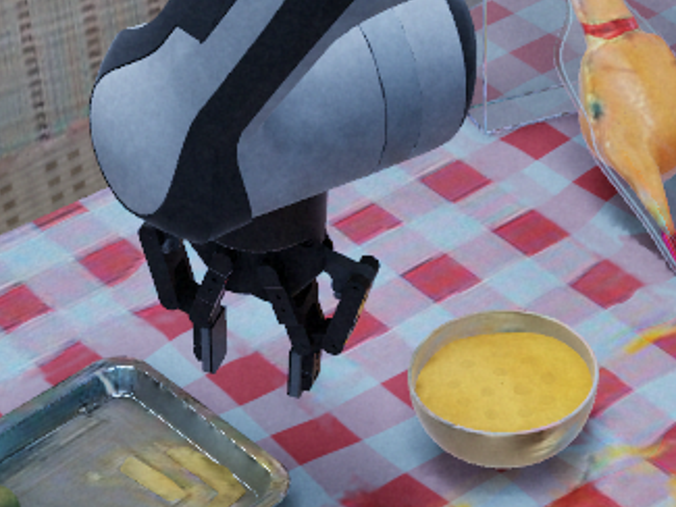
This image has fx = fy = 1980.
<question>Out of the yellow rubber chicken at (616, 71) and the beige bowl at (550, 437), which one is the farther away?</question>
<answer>The yellow rubber chicken.</answer>
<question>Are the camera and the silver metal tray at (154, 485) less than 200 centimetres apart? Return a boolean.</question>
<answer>True</answer>
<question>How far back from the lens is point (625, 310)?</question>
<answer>About 134 centimetres.</answer>
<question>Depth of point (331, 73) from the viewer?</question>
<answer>About 87 centimetres.</answer>
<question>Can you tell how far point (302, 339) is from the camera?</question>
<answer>About 111 centimetres.</answer>
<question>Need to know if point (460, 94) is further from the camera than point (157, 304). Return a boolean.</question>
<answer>False</answer>
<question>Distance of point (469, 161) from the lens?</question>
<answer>About 149 centimetres.</answer>
